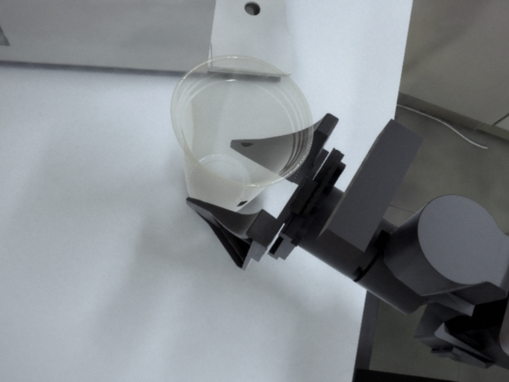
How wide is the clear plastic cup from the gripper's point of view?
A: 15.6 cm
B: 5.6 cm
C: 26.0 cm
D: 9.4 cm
D
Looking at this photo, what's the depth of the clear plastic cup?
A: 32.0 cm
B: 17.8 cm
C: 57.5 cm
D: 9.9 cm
A
